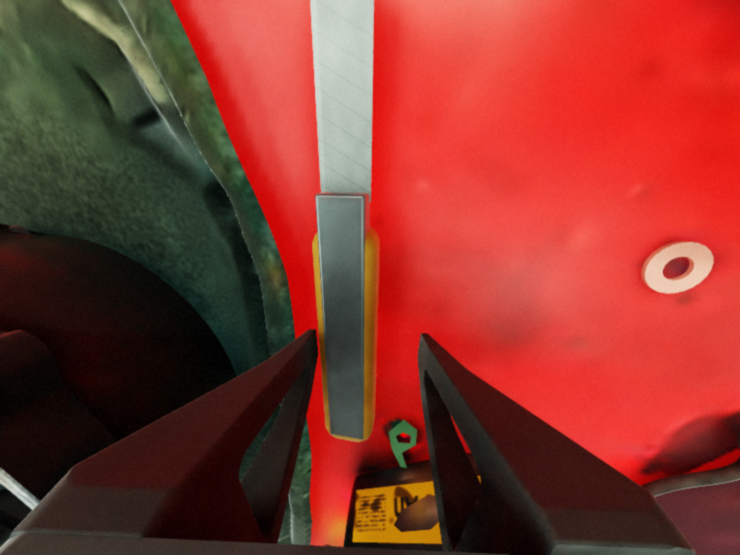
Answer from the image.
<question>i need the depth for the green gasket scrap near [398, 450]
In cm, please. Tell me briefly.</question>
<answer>14.3cm or so.</answer>
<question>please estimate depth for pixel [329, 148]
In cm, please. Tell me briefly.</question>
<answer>Around 8.6cm.</answer>
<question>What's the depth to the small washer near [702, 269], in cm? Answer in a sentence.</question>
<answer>The depth is 8.6cm.</answer>
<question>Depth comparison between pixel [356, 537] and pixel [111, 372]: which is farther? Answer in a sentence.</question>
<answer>It would be pixel [356, 537].</answer>
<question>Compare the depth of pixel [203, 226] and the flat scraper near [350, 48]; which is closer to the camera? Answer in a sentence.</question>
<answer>The flat scraper near [350, 48] is nearer.</answer>
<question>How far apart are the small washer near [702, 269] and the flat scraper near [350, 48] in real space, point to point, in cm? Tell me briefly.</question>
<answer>Around 13.3cm.</answer>
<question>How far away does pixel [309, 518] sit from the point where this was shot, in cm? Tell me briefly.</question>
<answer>Roughly 17.2cm from the viewpoint.</answer>
